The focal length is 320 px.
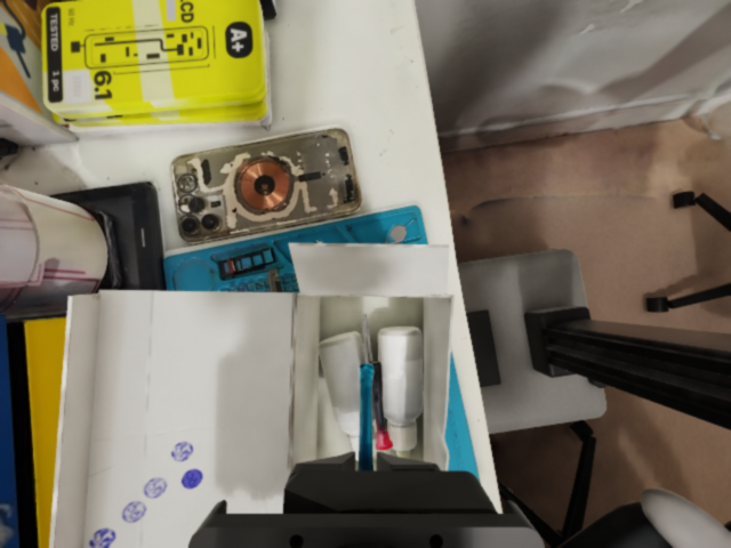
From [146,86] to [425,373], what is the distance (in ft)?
1.03

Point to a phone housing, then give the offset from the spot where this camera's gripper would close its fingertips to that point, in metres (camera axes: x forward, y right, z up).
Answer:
(276,163), offset (0.094, -0.078, 0.210)

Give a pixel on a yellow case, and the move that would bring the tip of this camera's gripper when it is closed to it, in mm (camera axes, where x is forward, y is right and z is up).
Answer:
(190, 119), offset (78, -146, 241)

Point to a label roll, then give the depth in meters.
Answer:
[75,272], 0.242 meters

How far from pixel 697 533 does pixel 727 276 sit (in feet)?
2.95

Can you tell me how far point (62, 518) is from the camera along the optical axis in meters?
0.13

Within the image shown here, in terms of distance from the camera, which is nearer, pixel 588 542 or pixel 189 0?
pixel 189 0

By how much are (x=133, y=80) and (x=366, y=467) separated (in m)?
0.32

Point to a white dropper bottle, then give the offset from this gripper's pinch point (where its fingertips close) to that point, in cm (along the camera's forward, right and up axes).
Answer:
[402,410], offset (4.8, 2.7, 1.1)

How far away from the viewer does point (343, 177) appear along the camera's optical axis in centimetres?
28.8

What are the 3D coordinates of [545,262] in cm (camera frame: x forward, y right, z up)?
(89.2, 49.4, 3.3)

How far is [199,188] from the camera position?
0.932 ft

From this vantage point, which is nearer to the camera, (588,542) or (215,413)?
(215,413)

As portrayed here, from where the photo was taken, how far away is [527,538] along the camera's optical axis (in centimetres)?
9.3

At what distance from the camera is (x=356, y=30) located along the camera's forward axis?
0.992ft

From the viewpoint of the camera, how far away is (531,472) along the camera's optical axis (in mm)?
1035

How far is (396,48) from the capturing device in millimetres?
301

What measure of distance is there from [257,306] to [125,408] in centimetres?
7.4

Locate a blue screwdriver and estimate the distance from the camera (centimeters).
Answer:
[367, 459], 18.5 centimeters

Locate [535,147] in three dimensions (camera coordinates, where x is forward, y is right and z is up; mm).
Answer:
(1110, 580, 431)

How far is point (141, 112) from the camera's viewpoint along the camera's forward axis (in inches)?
10.38

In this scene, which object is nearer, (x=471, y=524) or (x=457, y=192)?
(x=471, y=524)
